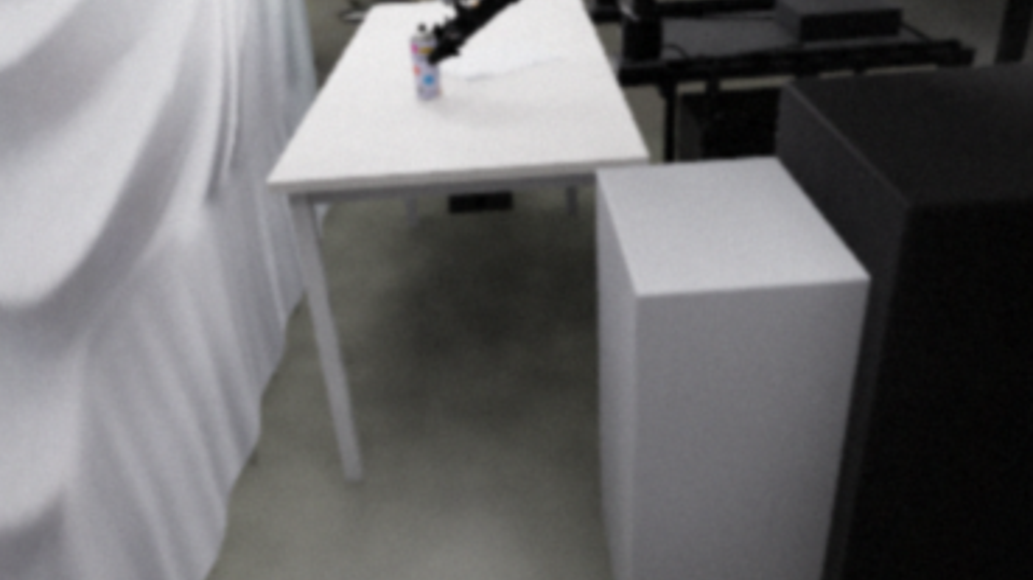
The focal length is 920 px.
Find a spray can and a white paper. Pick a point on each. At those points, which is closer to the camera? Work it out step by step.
Spray can: at (429, 91), depth ~ 205.3 cm
White paper: at (508, 54), depth ~ 233.8 cm
Comparison: 205.3 < 233.8
Answer: spray can
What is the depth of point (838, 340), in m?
1.27
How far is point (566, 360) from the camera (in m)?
2.51
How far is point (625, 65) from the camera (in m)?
2.12
